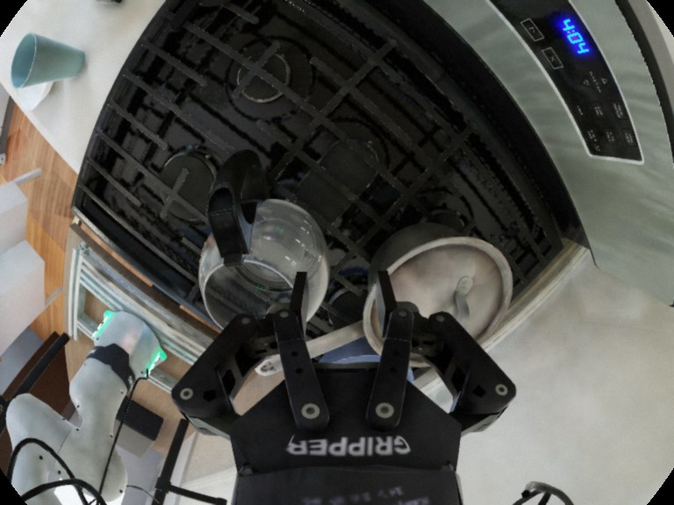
Range to the surface at [627, 242]? Tell me briefly.
It's roughly 206 mm from the lens.

Where along the depth axis is the surface at [397, 337], counting from the camera? Tell me briefly.
It's about 116 mm away.

Say how far the surface at [263, 330] is from the surface at [311, 68]. Tell me briefly.
Straight line: 353 mm.

Can you tell how far the surface at [228, 36] is from the camera? Tell me briefly.
292 mm or so.

What's the distance from my viewpoint to the surface at [415, 458]? Tell me briefly.
69 mm from the camera.

The surface at [263, 330] or the surface at [311, 68]: which one is nearer the camera? Tell me briefly.
The surface at [263, 330] is closer.

distance the surface at [415, 458] and the surface at [452, 324]
Tell me briefly.
Roughly 68 mm in a straight line.

how far away is the surface at [228, 36] from the surface at [397, 337]
Tell me briefly.
Roughly 434 mm in a straight line.

